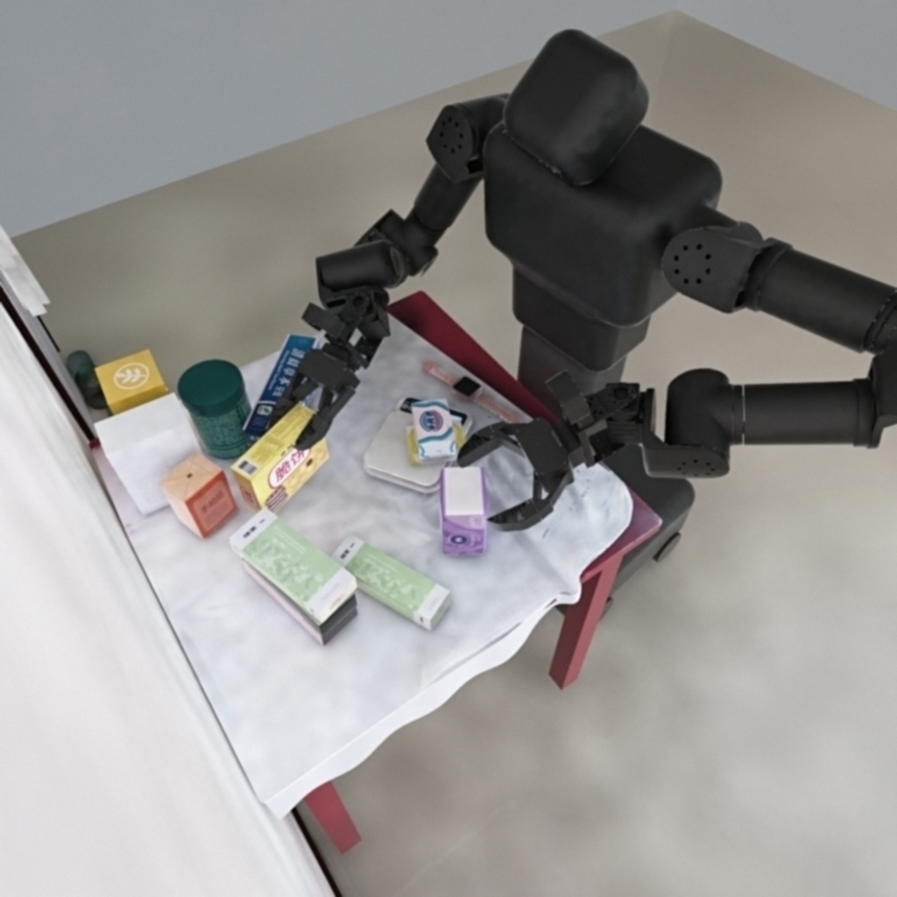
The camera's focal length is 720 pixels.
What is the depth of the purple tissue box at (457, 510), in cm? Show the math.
Real size ≈ 7.1 cm
Edge pixels: (439, 510), (487, 510)
Size in pixels = 487 − 439 = 48 px
Distance from the camera = focal length × real size ÷ size in pixels = 720 × 7.1 ÷ 48 = 106.5 cm
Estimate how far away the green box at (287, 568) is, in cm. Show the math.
Real size ≈ 7.6 cm
Edge pixels: (275, 584), (310, 541)
Size in pixels = √((310 − 275)² + (584 − 541)²) = 55 px
Distance from the camera = focal length × real size ÷ size in pixels = 720 × 7.6 ÷ 55 = 99.5 cm
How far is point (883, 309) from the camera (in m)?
0.839
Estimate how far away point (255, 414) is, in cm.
122.5
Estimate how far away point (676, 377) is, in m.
0.906
